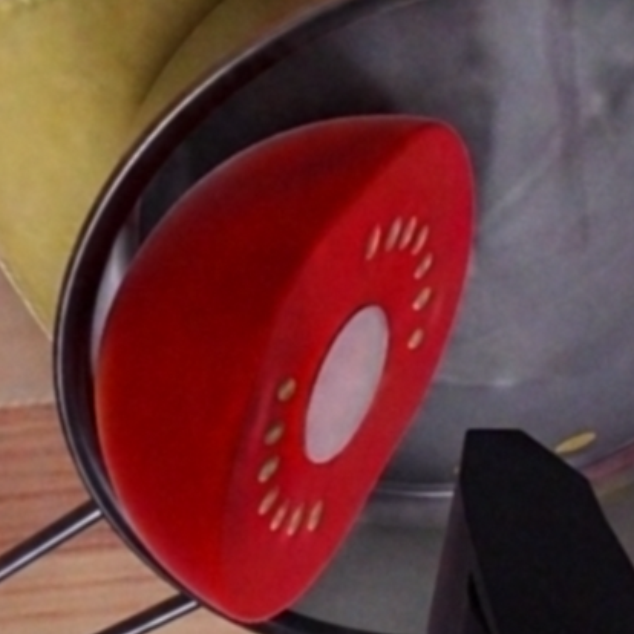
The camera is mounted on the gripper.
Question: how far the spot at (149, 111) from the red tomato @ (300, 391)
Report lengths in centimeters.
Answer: About 3.7 centimetres

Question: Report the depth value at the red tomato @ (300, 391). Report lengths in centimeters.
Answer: About 13.9 centimetres

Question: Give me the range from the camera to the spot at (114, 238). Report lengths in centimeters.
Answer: About 14.2 centimetres

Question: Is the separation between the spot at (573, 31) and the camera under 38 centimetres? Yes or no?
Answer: Yes

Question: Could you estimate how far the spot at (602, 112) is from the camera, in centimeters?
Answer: About 16.9 centimetres

